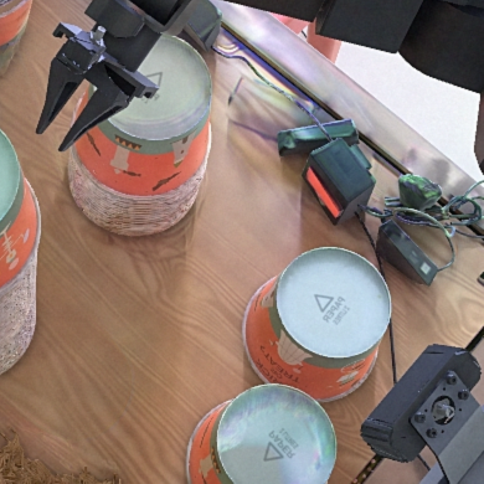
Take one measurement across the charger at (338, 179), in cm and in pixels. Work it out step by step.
Actual size ≈ 8.1 cm
Edges: (314, 195), (368, 161)
Apparent size = √((368 - 314)² + (195 - 161)²) = 64 px
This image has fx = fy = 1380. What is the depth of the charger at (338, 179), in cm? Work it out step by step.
Distance from the camera = focal length · actual size / apparent size = 1380 · 8.1 / 64 = 174.7 cm
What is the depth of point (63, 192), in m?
1.712
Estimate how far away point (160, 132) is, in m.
1.471
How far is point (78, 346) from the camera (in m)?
1.639
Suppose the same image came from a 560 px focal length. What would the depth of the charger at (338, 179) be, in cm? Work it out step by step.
Distance from the camera = focal length · actual size / apparent size = 560 · 8.1 / 64 = 70.9 cm
